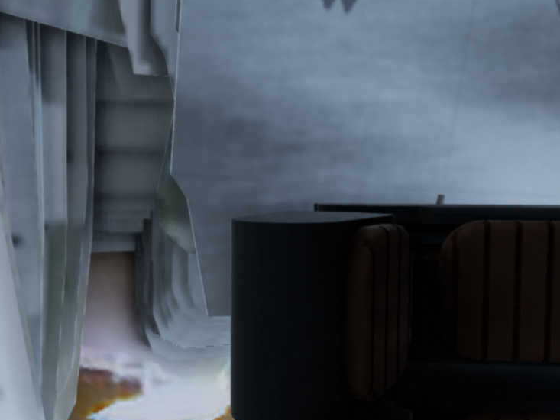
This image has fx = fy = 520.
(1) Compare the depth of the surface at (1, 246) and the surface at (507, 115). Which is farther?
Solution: The surface at (507, 115) lies farther out.
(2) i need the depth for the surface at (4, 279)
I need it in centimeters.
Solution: Roughly 8.0 centimeters.
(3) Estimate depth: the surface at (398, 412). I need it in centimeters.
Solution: Its depth is about 6.3 centimeters.
